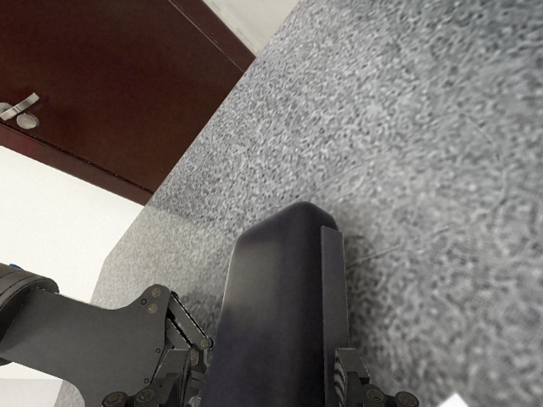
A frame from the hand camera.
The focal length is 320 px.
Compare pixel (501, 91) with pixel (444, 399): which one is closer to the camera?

pixel (444, 399)

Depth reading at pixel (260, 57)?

approximately 351 millimeters

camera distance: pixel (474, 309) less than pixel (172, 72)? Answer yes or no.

yes

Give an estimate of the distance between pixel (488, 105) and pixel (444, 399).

approximately 145 millimeters

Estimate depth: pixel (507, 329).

approximately 131 millimeters

